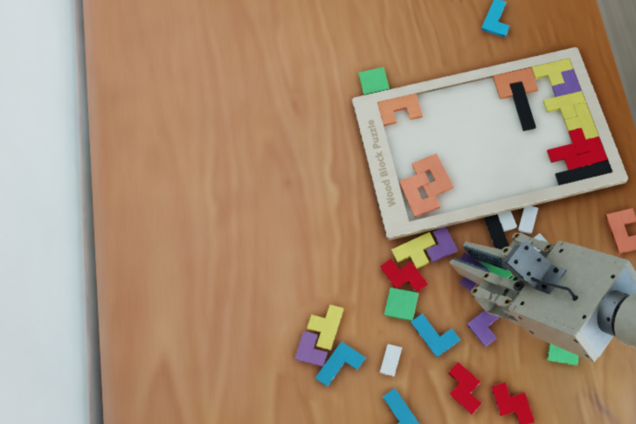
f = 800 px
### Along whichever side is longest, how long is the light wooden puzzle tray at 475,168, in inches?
10.5 inches.

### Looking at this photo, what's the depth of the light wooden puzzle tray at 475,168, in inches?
34.3 inches.

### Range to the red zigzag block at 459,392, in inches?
31.1 inches.

